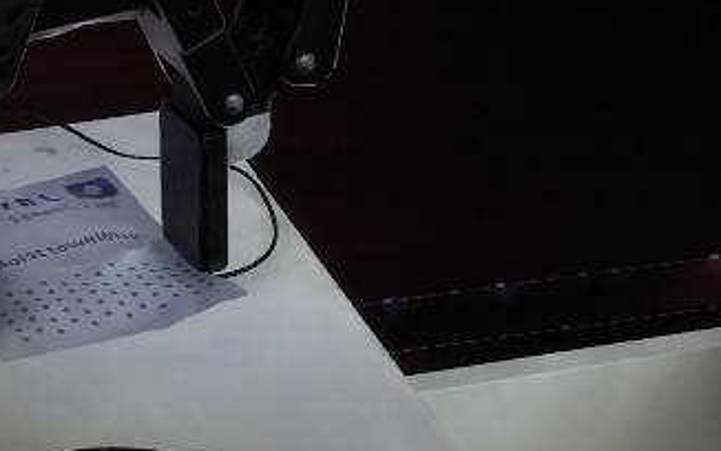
Would the flat square packet at pixel 116,253 be more than 0.8 meters from the camera in this shot? Yes or no? Answer: yes
What's the depth of the spot at 85,144 in this frame? Measure in metres. Round it. Reply in plain English. Answer: 1.4 meters or so.
Tell me the distance between the camera and the spot at 105,348. Measure in metres. Round it. Reply in plain English. Answer: It's roughly 1.3 meters from the lens.
How much distance separates the camera from the spot at 664,394? Measure in metres. Round it. Reply in plain English. Answer: That's 1.4 meters.
is the spot at 593,237 behind the spot at 178,96 depth-wise
Yes or no? Answer: yes
what depth is the spot at 396,93 at
Measure in metres. Round it. Reply in plain English. Answer: Approximately 2.1 meters.
